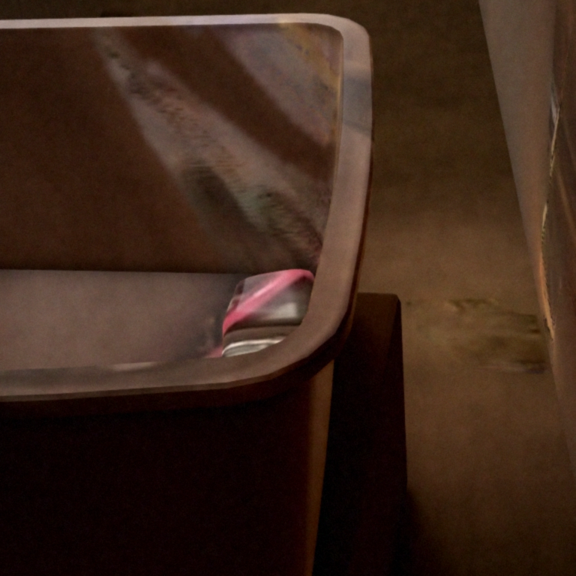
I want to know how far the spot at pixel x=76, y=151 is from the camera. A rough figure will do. 0.39 m.
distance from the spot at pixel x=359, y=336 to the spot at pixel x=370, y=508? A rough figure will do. 0.07 m.
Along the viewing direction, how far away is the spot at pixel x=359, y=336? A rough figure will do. 0.37 m.
